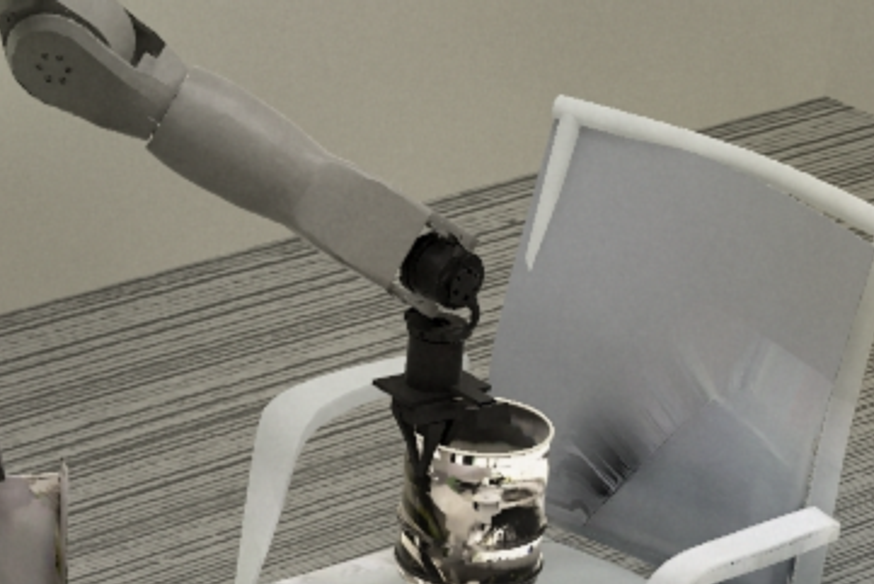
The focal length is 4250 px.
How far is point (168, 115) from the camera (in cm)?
414.7
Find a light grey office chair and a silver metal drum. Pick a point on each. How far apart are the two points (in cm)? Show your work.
Light grey office chair: at (659, 371), depth: about 450.8 cm
Silver metal drum: at (444, 514), depth: about 430.7 cm
Gap in the image plane: about 27.3 cm
Depth gap = 450.8 - 430.7 = 20.1 cm
Distance = sqrt(gap in the image plane^2 + depth gap^2) = sqrt(27.3^2 + 20.1^2) = 33.9 cm
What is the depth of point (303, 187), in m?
4.166
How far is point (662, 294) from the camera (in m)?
4.509
